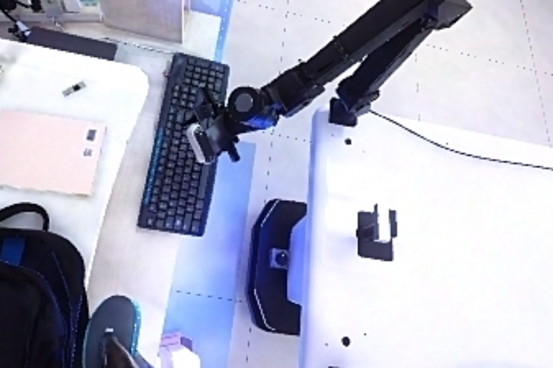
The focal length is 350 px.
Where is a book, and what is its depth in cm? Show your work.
Position in the image: (53, 160)
Edges: (37, 190), (48, 115)
Span in the image = √((48 - 37)² + (190 - 115)²) = 76 px
Real span ≈ 16.1 cm
Distance = focal length × real span / span in the image = 350 × 16.1 / 76 = 74.1 cm
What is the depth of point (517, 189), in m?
0.919
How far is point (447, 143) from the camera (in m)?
0.938
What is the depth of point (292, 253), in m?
1.347
